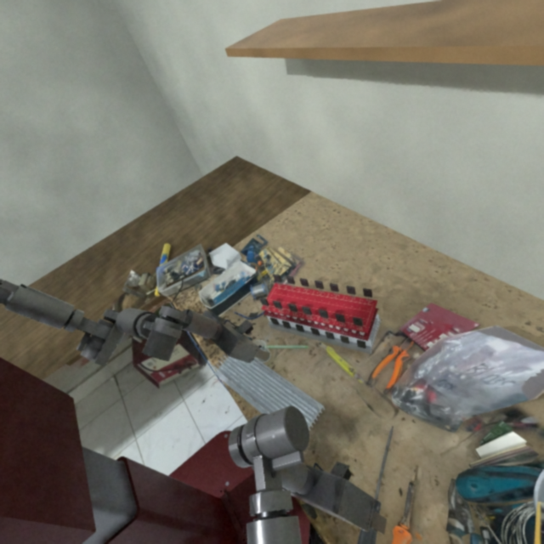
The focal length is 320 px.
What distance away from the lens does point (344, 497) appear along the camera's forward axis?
449 mm

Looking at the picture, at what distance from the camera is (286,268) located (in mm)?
1112

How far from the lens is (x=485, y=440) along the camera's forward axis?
624mm

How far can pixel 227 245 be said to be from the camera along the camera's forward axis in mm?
1273

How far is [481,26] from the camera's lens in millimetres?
443

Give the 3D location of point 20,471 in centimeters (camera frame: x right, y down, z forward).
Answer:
(-32.5, 25.8, 41.7)

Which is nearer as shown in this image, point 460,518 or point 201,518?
point 460,518

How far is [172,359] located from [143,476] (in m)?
1.052

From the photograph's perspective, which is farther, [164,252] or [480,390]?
[164,252]

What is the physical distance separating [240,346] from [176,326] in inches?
6.17

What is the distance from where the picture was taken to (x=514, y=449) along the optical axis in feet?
1.908

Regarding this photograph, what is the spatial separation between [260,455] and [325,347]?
505 mm

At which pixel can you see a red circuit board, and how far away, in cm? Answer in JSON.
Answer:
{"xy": [331, 304], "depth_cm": 85.0}

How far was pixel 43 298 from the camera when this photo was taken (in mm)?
699

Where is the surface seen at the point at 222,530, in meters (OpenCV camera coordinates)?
(-0.139, 0.725, 0.903)

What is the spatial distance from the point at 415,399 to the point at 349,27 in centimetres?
78.2

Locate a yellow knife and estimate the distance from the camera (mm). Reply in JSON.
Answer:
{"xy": [337, 359], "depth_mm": 836}

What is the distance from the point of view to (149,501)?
670 millimetres

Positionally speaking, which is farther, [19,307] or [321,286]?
[321,286]
